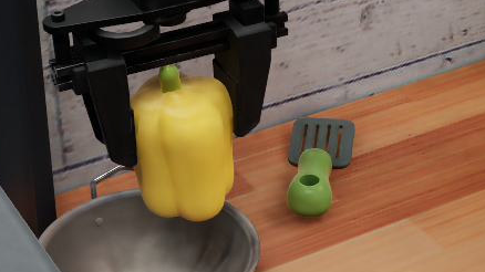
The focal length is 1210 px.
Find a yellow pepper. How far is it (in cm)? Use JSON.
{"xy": [196, 135], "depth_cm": 48.9}
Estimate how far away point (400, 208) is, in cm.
60.3
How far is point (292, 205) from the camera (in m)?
0.592
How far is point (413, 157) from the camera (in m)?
0.643
